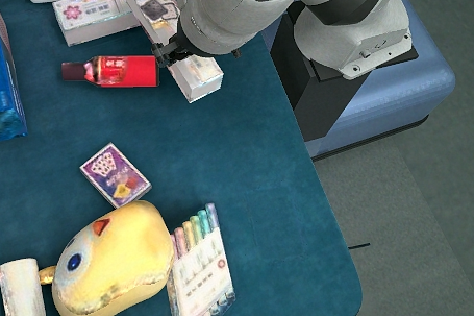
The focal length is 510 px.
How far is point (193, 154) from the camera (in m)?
0.810
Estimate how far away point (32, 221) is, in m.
0.737
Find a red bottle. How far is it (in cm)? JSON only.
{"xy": [123, 74], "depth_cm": 80.1}
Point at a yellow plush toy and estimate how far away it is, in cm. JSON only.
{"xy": [135, 253], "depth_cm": 65.2}
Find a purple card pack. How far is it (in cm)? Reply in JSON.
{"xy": [117, 167], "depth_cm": 76.6}
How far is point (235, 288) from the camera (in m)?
0.739
